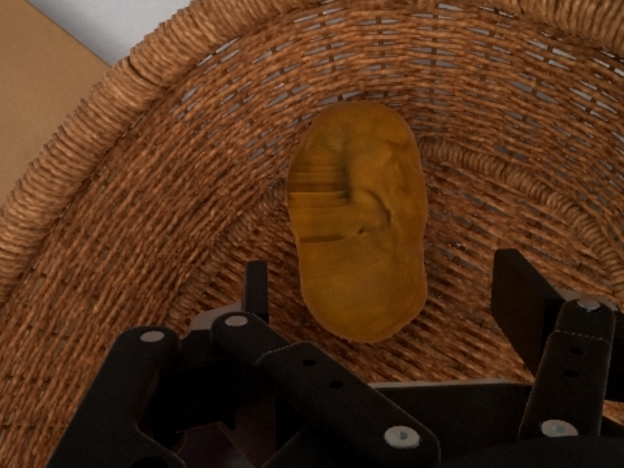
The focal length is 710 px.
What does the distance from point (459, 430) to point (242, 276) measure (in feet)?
0.635

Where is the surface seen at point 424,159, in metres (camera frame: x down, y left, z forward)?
(-0.032, -0.047, 0.300)

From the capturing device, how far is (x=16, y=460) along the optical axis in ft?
0.918

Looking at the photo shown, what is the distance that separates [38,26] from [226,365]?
0.286m

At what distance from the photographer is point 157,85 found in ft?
0.822

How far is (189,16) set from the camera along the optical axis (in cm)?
24.7

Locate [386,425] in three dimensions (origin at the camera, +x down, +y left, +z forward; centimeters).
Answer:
(3.1, -1.2, 11.7)

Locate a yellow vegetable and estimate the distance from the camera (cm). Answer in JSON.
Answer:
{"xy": [369, 298], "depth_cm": 24.1}

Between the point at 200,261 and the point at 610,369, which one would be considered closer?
the point at 610,369

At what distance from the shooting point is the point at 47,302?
0.271m

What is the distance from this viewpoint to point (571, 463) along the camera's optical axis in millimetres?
77

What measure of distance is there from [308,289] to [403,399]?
120mm

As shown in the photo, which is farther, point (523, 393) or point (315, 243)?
point (315, 243)

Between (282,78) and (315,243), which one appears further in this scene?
(282,78)

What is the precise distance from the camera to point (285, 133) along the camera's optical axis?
0.294 metres

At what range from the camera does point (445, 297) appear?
0.288 m

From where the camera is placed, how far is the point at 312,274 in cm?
25.0

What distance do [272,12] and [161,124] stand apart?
2.37 inches
